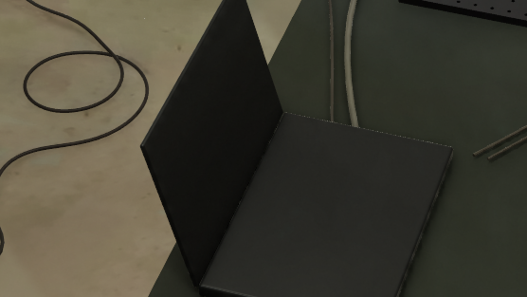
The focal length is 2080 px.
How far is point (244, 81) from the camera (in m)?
2.73
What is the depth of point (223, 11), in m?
2.68
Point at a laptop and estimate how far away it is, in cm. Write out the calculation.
Position in the image: (363, 240)
Endpoints: (163, 104), (416, 248)
Size in pixels = √((416 - 163)² + (248 - 104)²) = 291 px
Physical size ≈ 38.2 cm
Distance = focal length · physical size / size in pixels = 2080 · 38.2 / 291 = 273.0 cm
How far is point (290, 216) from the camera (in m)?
2.69
